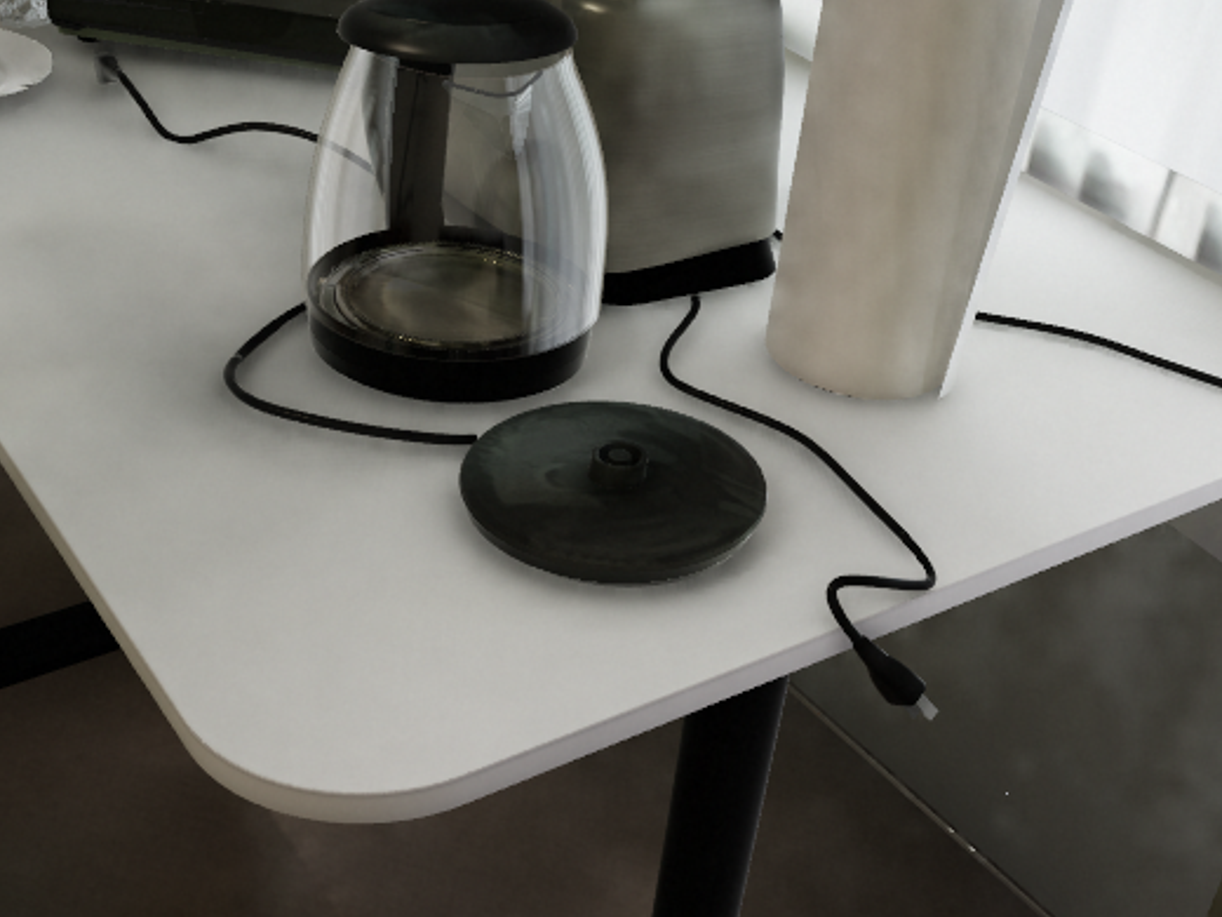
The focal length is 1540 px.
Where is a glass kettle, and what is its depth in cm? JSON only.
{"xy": [508, 182], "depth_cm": 75.4}
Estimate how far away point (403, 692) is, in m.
0.62
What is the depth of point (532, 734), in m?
0.61
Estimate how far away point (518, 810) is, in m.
1.61
